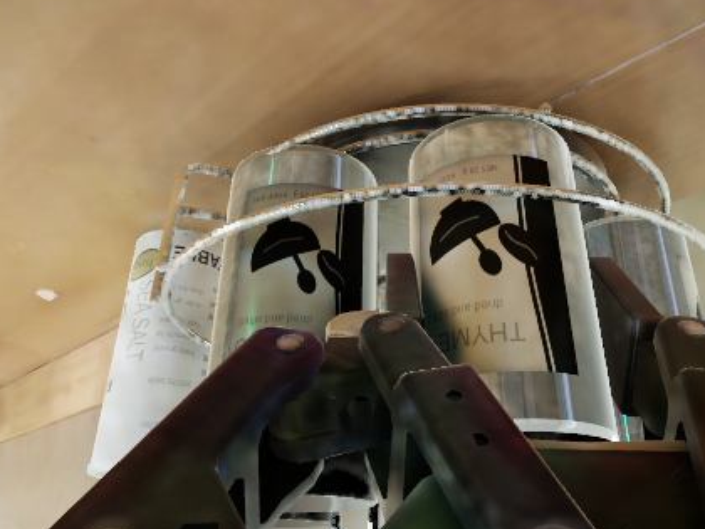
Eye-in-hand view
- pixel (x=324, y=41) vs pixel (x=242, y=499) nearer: Pixel (x=242, y=499).
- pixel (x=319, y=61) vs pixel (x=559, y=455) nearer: Pixel (x=559, y=455).
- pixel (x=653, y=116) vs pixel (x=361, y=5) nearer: Pixel (x=361, y=5).
